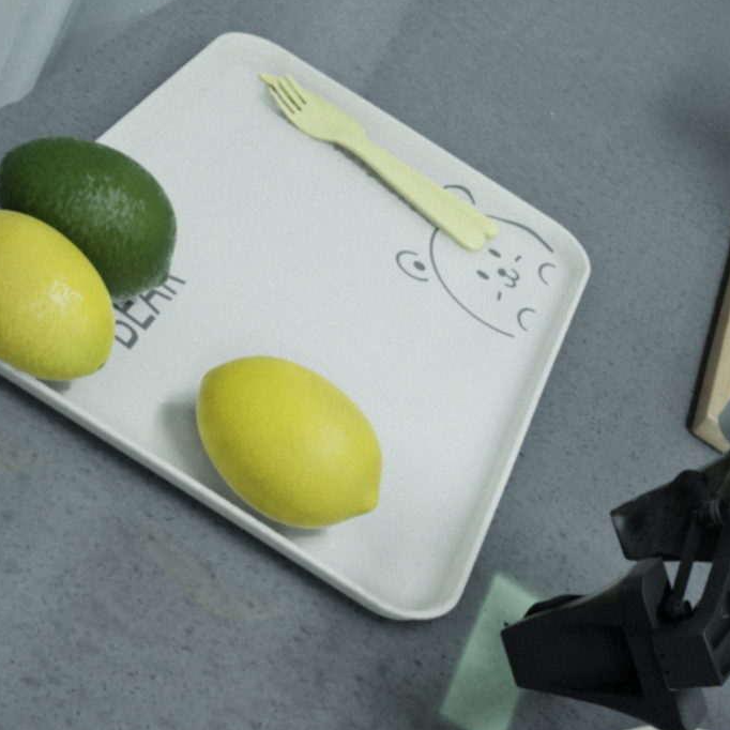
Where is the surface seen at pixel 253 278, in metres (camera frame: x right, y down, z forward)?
(-0.056, -0.043, 0.787)

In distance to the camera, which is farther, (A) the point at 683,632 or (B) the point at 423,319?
(B) the point at 423,319

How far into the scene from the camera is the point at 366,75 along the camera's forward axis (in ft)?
3.292

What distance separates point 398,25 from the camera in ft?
3.532

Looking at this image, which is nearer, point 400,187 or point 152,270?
point 152,270

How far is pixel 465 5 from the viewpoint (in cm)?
115.1

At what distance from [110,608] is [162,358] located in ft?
0.484

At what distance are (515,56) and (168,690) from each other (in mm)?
669

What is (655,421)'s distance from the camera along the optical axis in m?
0.875

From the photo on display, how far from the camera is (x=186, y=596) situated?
2.043ft

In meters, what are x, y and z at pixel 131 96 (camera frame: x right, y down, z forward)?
(-0.128, -0.147, 0.858)

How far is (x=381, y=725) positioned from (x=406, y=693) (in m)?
0.023

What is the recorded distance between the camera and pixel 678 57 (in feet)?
4.187

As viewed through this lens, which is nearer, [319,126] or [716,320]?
[319,126]

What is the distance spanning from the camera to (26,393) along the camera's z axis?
26.02 inches

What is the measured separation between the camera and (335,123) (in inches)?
36.29

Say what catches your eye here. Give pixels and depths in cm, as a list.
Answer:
- yellow lemon (289,443): 63.4 cm
- light yellow fork (307,120): 91.7 cm

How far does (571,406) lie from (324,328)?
0.492 feet
